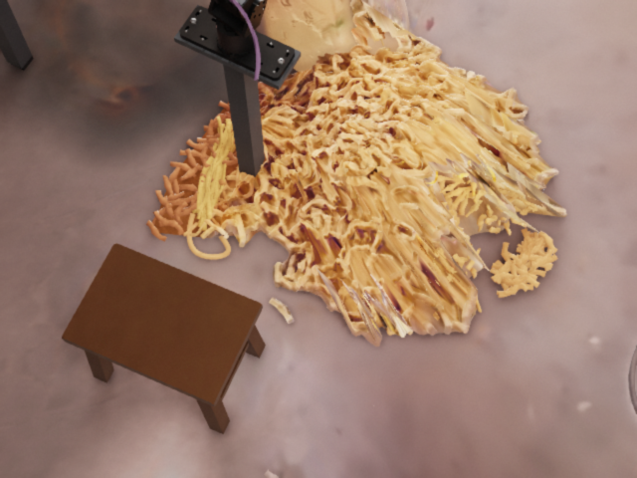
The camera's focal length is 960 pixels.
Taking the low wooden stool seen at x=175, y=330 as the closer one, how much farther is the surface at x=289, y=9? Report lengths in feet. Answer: 1.3 ft
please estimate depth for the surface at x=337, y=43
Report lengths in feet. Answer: 7.0 ft
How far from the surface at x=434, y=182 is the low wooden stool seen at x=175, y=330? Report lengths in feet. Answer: 1.9 ft
